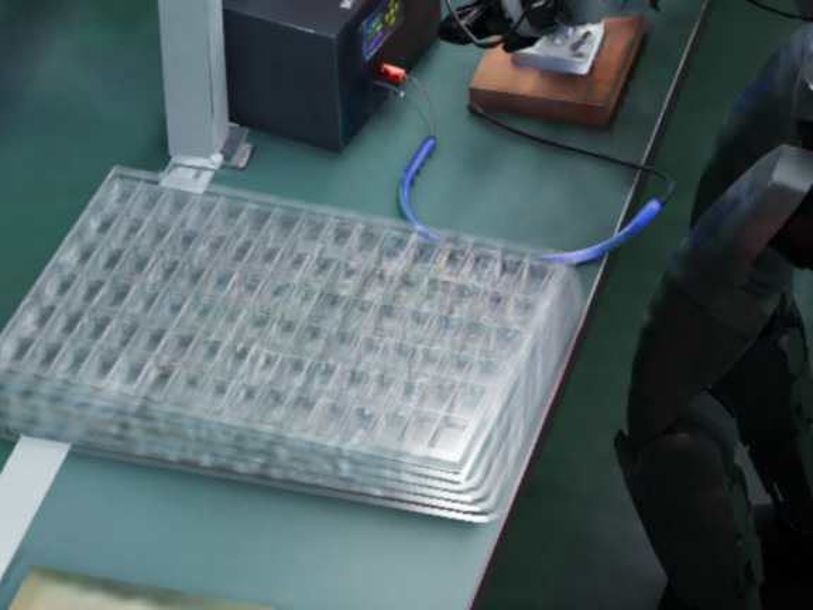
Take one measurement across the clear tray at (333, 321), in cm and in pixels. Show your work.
Real size ≈ 40.7 cm
Edge pixels: (45, 267), (522, 368)
Size in pixels = sqrt((522 - 45)^2 + (368 - 267)^2) = 488 px
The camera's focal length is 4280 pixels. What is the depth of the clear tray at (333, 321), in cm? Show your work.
Depth = focal length * real size / size in pixels = 4280 * 40.7 / 488 = 357.0 cm
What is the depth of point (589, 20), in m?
3.518
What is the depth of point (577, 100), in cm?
367.1
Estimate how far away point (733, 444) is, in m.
3.989
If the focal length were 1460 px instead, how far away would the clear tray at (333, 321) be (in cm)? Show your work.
Depth = focal length * real size / size in pixels = 1460 * 40.7 / 488 = 121.8 cm
